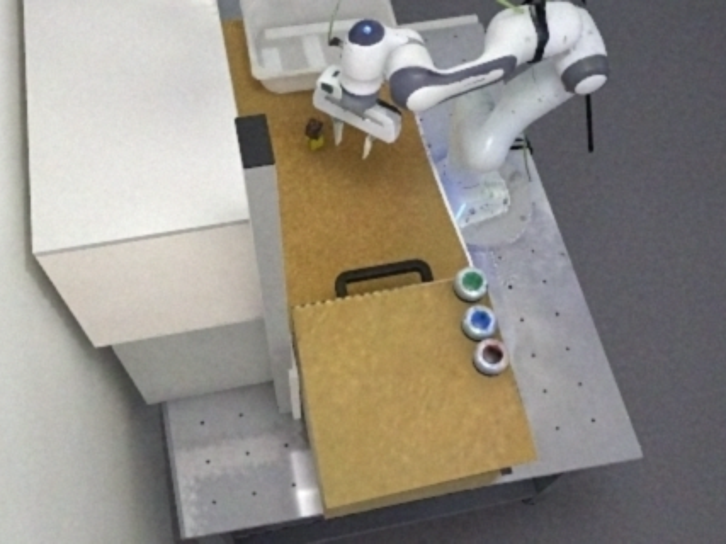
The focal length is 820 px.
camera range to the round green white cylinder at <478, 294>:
1.7 m
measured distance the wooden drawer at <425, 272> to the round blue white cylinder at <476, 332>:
0.2 m
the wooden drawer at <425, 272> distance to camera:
1.8 m
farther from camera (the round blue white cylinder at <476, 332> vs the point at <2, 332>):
the round blue white cylinder at <476, 332>
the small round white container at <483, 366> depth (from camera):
1.6 m
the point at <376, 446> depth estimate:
1.6 m
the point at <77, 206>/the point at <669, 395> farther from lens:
the point at <669, 395>
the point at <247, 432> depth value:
2.0 m
